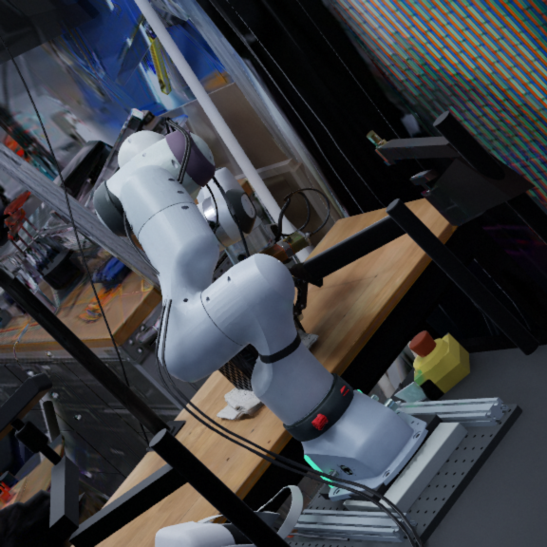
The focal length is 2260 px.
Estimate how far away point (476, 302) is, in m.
3.580
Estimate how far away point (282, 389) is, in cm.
356.4
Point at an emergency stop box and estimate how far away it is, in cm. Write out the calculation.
Position in the image: (436, 380)
Endpoints: (415, 336), (455, 384)
Apparent size = sqrt((455 - 415)^2 + (384 - 336)^2) = 62 px
Real size ≈ 10.4 cm
Depth = focal length * real size / apparent size = 2260 * 10.4 / 62 = 379.1 cm
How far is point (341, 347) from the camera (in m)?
4.093
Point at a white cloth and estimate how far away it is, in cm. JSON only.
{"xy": [235, 405], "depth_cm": 424.2}
